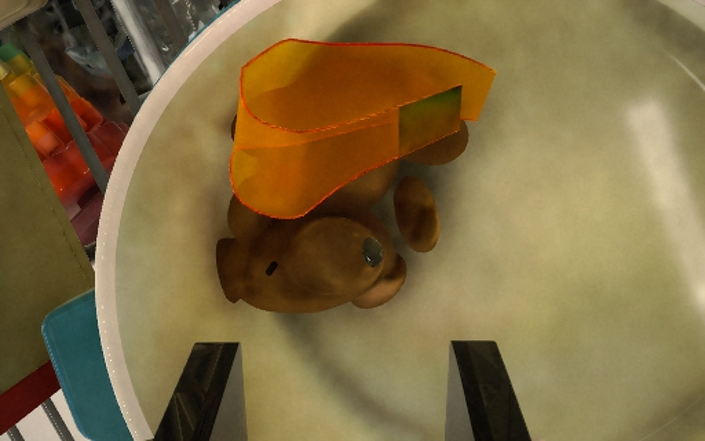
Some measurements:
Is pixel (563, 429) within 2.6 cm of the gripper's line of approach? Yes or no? No
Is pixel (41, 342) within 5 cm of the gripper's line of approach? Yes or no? No
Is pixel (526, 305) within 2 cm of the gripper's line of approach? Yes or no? No
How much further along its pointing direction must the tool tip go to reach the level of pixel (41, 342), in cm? 3.9 cm
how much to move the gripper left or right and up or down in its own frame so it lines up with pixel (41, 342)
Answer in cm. Left 7.0 cm; down 1.1 cm
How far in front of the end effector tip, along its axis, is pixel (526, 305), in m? 0.039 m
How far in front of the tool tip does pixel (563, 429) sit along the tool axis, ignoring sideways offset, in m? 0.036 m
